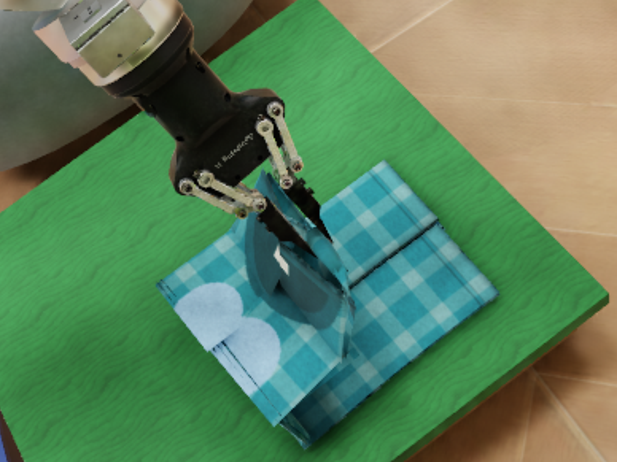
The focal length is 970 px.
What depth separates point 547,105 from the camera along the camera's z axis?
3.195 ft

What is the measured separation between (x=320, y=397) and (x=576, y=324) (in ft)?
0.71

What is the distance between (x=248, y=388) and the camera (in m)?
0.74

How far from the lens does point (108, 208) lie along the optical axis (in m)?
0.95

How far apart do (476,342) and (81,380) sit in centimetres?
35.3

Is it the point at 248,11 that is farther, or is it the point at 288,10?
the point at 248,11

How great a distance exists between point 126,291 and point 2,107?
0.23m

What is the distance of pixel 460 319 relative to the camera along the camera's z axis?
31.23 inches

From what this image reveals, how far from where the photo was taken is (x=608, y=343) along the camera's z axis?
2.787 ft

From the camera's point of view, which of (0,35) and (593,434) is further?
(0,35)

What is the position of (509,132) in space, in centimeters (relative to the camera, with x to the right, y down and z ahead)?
(20.3, -9.9, 97.2)

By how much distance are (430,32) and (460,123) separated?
127mm

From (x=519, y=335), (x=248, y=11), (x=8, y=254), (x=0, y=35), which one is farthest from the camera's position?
(x=248, y=11)

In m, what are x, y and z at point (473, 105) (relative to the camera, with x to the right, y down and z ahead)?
(0.171, -0.130, 0.999)

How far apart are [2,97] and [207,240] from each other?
0.25 metres

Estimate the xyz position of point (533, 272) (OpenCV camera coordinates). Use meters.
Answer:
(0.186, 0.034, 0.801)

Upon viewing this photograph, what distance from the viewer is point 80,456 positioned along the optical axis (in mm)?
842

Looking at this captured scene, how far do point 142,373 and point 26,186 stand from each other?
0.36 metres

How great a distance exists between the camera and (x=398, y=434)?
0.77 meters

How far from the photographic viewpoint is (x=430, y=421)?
0.77m

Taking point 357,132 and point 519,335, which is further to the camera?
point 357,132

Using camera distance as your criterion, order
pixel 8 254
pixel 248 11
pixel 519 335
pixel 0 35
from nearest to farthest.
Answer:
pixel 519 335
pixel 0 35
pixel 8 254
pixel 248 11

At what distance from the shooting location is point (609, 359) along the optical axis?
0.84m
